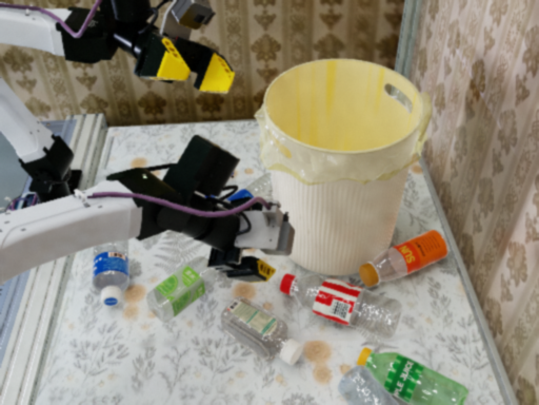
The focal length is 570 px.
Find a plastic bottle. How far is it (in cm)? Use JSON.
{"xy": [353, 313], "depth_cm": 91.7}
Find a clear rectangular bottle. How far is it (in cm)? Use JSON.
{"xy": [257, 323], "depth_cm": 89.3}
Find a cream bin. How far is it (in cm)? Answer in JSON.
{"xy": [337, 212], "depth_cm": 90.2}
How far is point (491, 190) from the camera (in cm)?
92.2
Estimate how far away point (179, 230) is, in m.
0.711
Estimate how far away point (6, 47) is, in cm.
127.5
